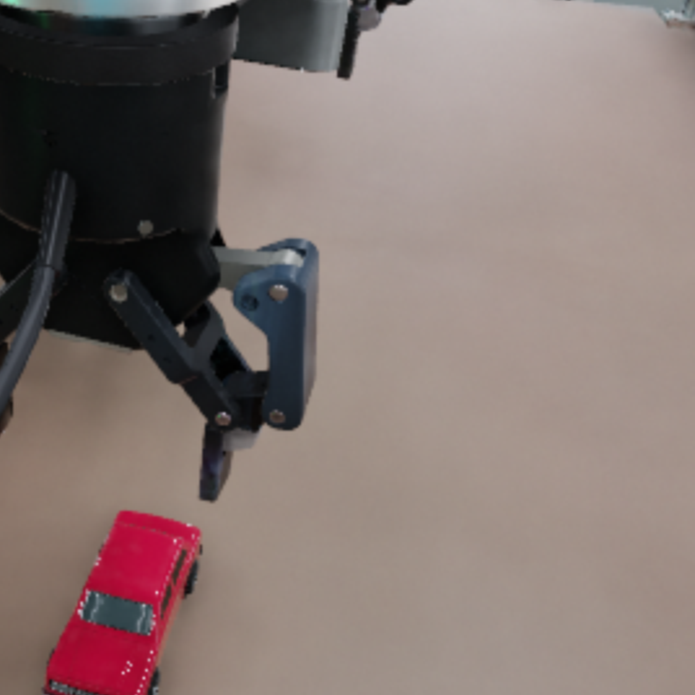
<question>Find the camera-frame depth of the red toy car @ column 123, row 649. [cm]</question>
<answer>39.3</answer>
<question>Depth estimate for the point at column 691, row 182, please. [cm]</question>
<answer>98.5</answer>
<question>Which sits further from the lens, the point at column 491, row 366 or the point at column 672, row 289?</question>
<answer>point at column 672, row 289</answer>
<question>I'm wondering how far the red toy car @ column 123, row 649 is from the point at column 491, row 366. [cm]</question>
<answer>35.3</answer>
